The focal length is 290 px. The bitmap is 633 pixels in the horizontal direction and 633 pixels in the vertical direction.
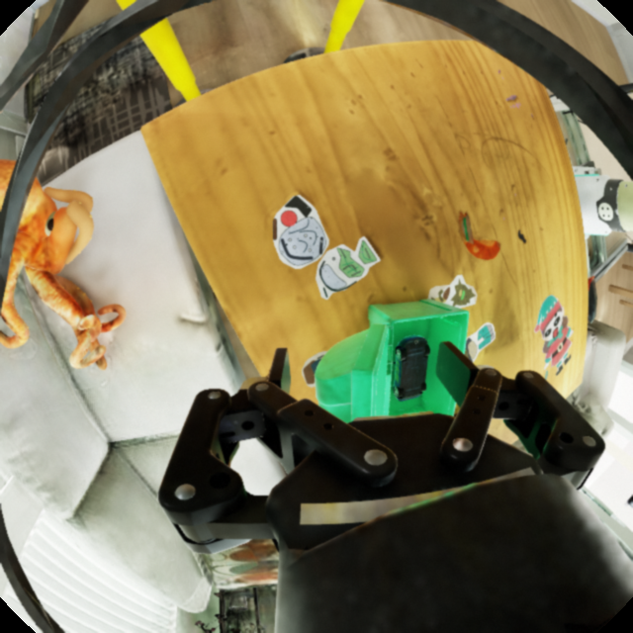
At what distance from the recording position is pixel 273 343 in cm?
26.7

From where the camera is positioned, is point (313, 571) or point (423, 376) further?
point (423, 376)

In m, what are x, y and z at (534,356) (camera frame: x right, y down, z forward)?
(0.320, 0.059, 0.341)

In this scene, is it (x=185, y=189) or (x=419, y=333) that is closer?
(x=185, y=189)

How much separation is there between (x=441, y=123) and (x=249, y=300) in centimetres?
25.9

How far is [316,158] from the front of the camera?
0.226 m

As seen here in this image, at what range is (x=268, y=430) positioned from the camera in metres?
0.111

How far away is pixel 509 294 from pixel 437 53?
0.293 meters

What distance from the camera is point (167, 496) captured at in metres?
0.057

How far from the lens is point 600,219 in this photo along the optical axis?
391mm

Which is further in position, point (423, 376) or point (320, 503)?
point (423, 376)

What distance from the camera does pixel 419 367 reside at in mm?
272

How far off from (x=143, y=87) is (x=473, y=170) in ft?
4.387

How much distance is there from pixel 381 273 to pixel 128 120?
4.242 ft

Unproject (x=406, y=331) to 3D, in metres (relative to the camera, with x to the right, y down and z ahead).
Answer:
(0.090, 0.015, 0.283)

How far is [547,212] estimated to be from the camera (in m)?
0.279

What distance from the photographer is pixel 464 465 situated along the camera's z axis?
0.208ft
